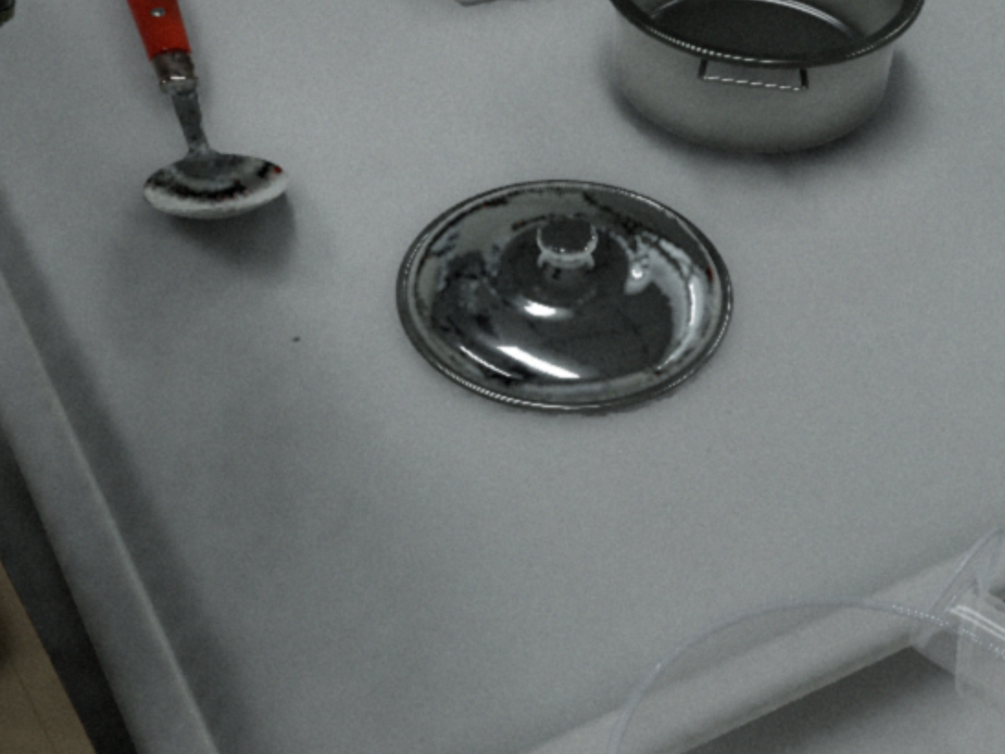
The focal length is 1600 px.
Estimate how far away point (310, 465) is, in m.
0.403
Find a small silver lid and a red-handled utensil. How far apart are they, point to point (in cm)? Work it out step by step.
Small silver lid: pixel (613, 255), depth ≈ 44.0 cm
Red-handled utensil: pixel (226, 178), depth ≈ 47.4 cm
Gap in the image plane ≈ 11.6 cm
Depth gap = 47.4 − 44.0 = 3.4 cm
Total distance = √(gap in the image plane² + depth gap²) = √(11.6² + 3.4²) = 12.1 cm
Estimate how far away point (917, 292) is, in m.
0.451
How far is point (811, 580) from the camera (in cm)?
38.4
